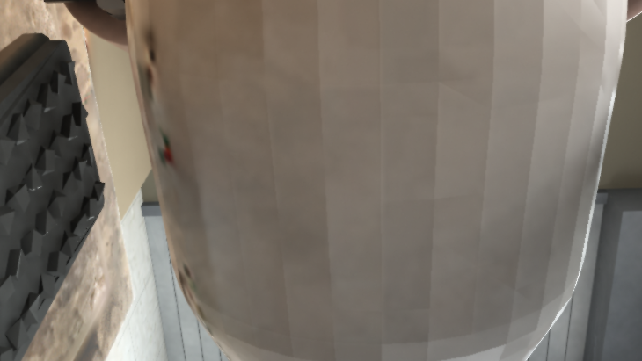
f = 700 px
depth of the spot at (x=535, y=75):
6.2 centimeters.
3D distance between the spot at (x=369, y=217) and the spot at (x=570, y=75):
2.3 centimeters.
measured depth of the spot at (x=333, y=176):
6.3 centimeters.
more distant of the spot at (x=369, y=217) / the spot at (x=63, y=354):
The spot at (x=63, y=354).
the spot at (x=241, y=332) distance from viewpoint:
7.6 centimeters.
